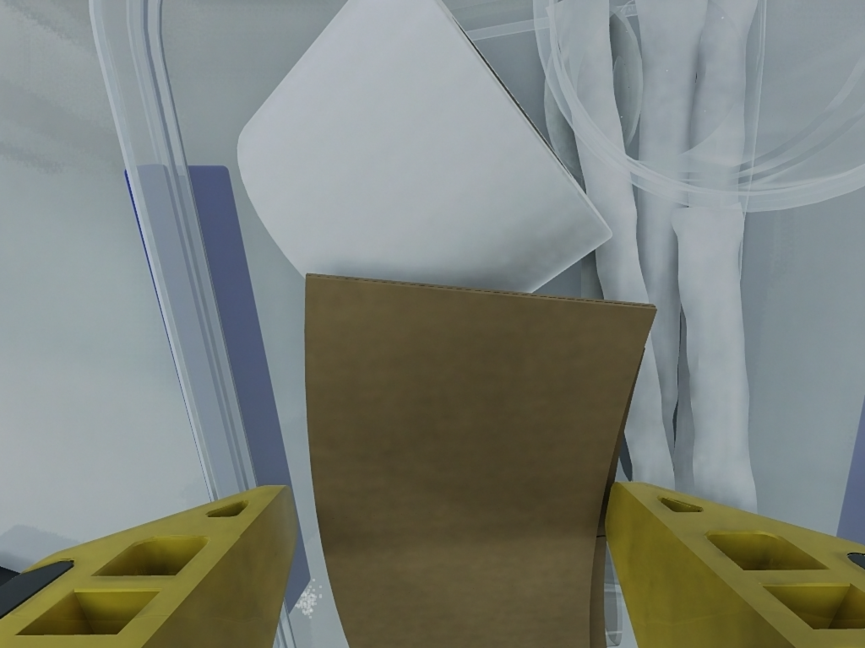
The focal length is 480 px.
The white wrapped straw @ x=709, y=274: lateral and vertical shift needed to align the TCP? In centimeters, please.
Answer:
Right: 5.5 cm, then up: 4.0 cm
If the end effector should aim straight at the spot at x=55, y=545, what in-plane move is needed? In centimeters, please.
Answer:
Left: 19.4 cm, then down: 13.0 cm
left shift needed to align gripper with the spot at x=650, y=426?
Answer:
No
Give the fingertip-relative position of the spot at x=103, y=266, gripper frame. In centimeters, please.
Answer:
Left: 12.5 cm, then up: 1.8 cm, then forward: 9.7 cm
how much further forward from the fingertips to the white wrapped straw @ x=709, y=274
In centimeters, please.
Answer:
2.4 cm
